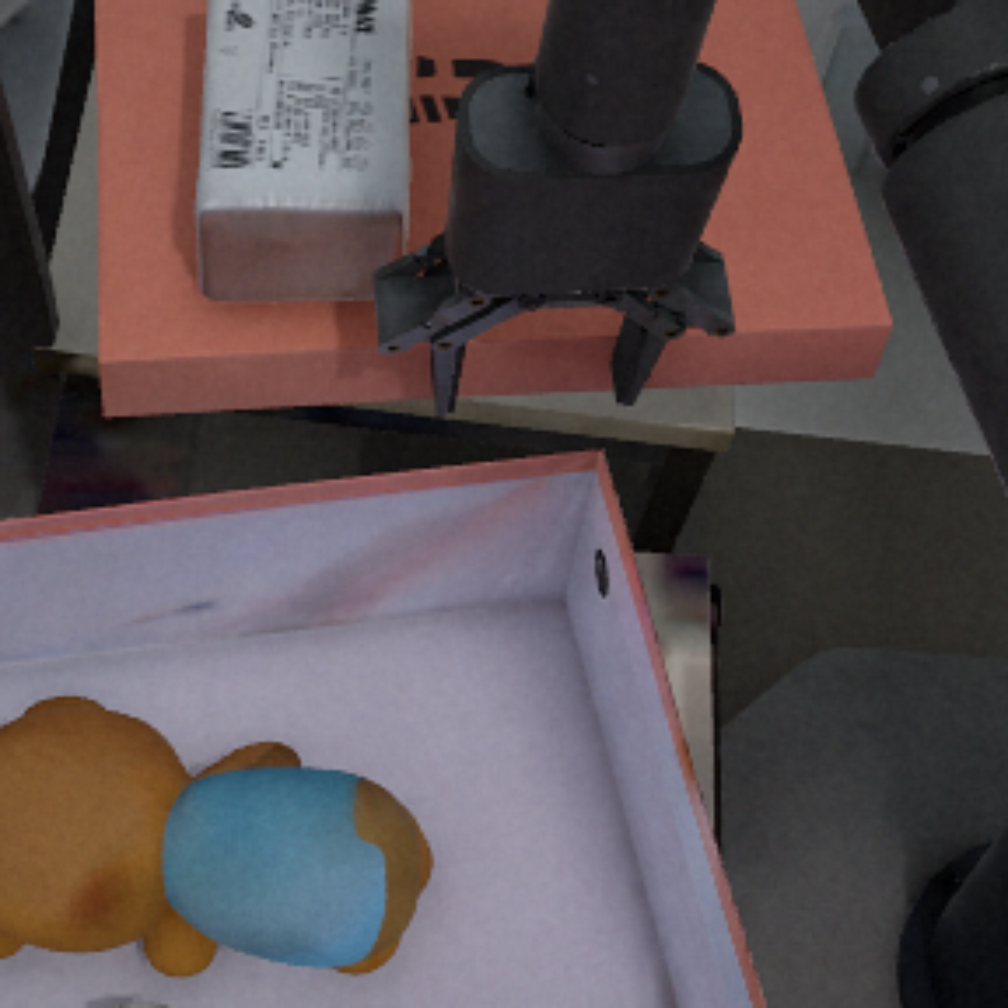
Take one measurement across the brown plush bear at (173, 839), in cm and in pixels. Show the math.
Physical size ≈ 8.6 cm
Endpoints: (161, 972), (181, 759)
Size in the image = sqrt((181 - 161)^2 + (972 - 759)^2) = 214 px
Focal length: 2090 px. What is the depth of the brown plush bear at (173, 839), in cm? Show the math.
Depth = focal length * physical size / size in the image = 2090 * 8.6 / 214 = 84.0 cm
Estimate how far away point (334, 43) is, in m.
0.854
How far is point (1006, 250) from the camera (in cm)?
48.0
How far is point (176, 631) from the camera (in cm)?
94.7
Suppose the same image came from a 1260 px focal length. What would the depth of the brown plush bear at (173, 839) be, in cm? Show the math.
Depth = focal length * physical size / size in the image = 1260 * 8.6 / 214 = 50.6 cm
